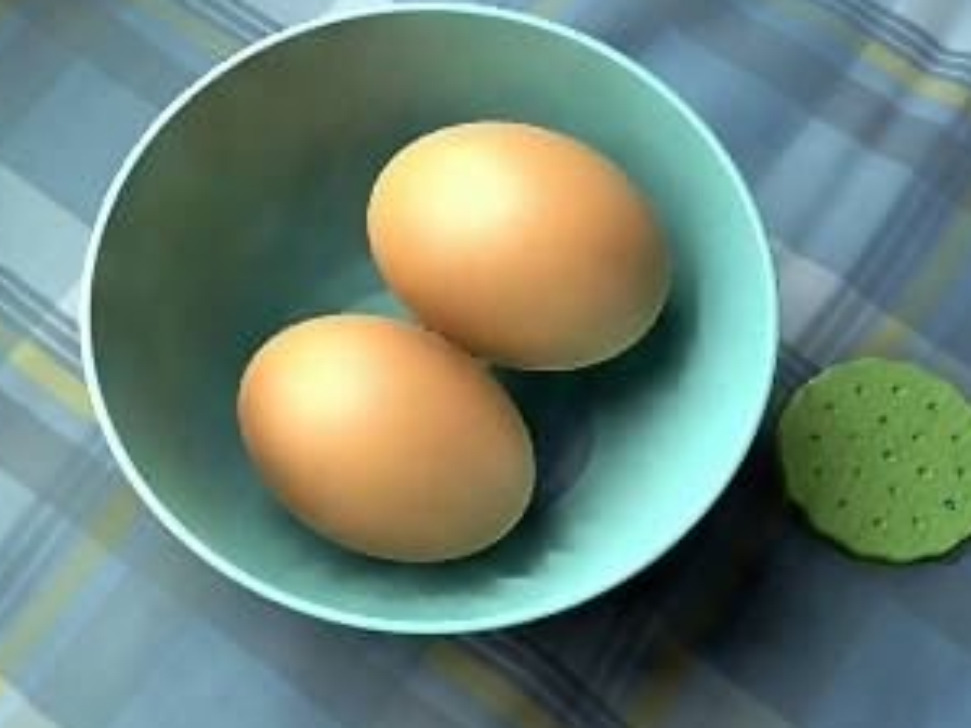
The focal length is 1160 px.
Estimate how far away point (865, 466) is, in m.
0.237
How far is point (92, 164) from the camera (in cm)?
27.4
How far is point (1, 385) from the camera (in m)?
0.254
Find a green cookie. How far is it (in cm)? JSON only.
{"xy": [862, 446], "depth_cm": 23.9}
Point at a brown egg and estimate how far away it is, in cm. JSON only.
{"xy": [488, 222], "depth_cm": 20.0}
